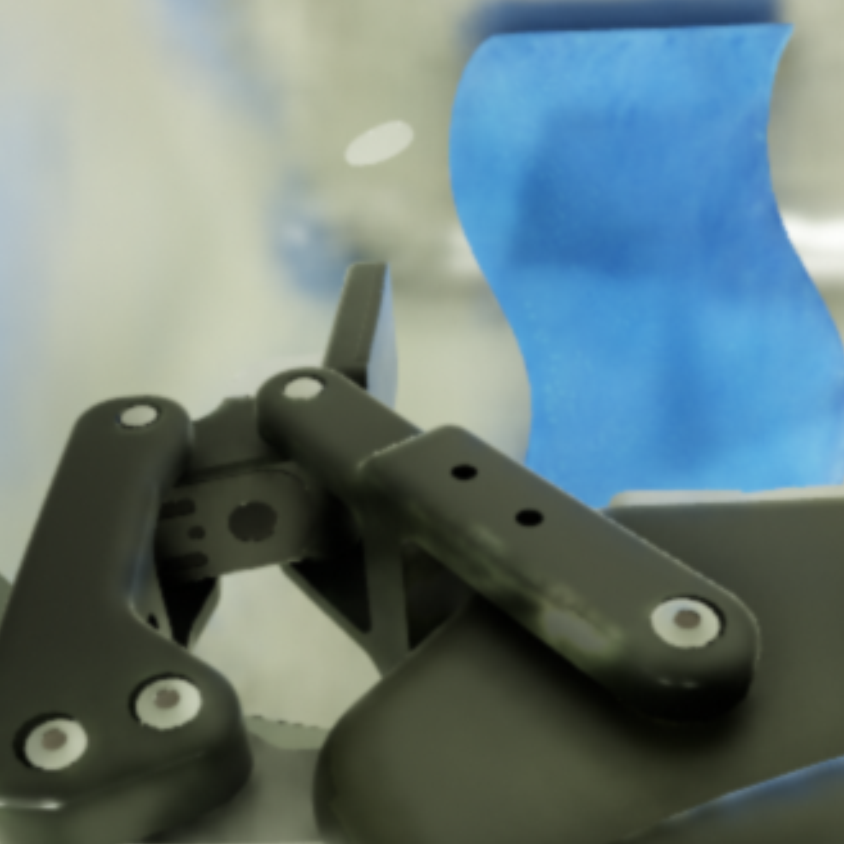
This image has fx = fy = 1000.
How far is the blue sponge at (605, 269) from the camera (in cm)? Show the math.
Physical size ≈ 6.2 cm
Opposite edges: (490, 288), (789, 239)
Size in the image = √((789 - 490)² + (288 - 239)²) = 303 px
Depth = focal length × physical size / size in the image = 1000 × 6.2 / 303 = 20.5 cm
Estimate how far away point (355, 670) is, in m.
0.20
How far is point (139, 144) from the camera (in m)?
0.19
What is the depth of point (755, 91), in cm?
19.7
